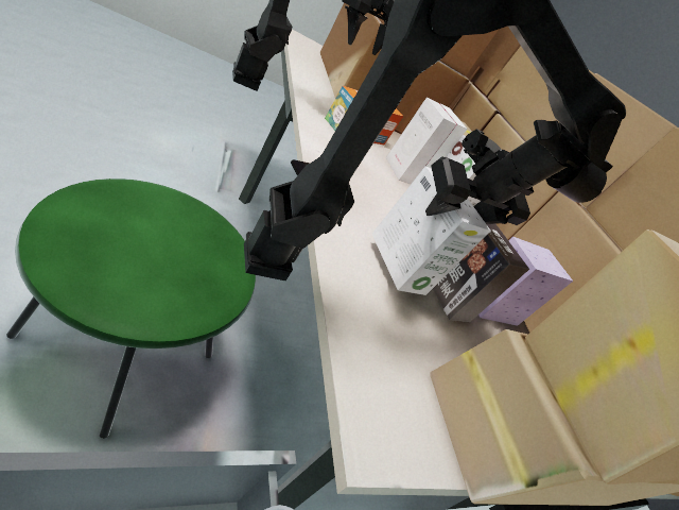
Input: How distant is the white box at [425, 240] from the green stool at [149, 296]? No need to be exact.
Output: 0.57 meters
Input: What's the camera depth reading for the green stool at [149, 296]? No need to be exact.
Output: 0.85 meters
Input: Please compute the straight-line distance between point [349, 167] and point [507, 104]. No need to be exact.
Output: 0.85 meters
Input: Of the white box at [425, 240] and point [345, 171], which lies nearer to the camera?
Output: Point [345, 171]
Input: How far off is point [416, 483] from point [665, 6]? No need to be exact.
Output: 2.28 meters
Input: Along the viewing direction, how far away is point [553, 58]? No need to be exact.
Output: 0.44 meters
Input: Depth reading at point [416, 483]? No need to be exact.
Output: 0.48 meters
